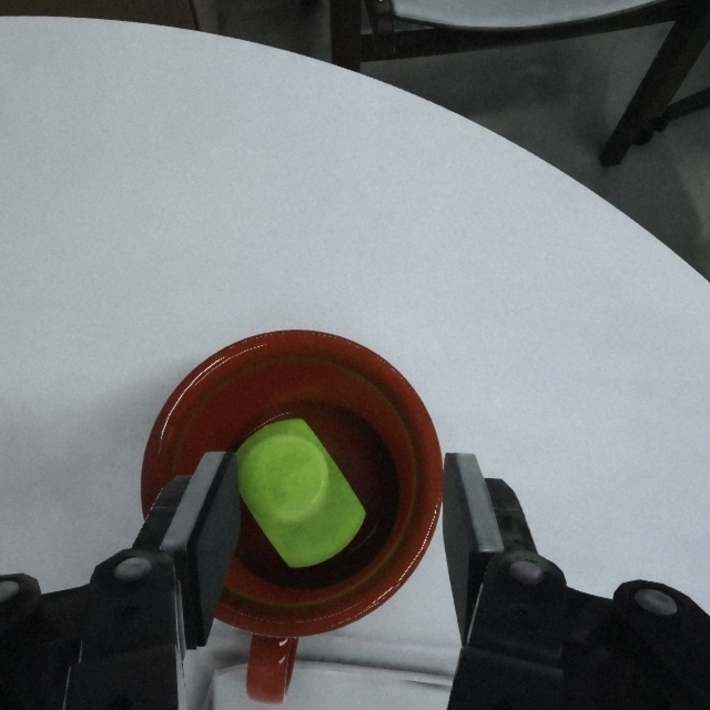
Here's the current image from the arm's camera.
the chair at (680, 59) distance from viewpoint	90.1 cm
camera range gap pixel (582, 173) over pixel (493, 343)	87.6 cm
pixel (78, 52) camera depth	33.1 cm
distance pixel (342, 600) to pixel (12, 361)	19.2 cm
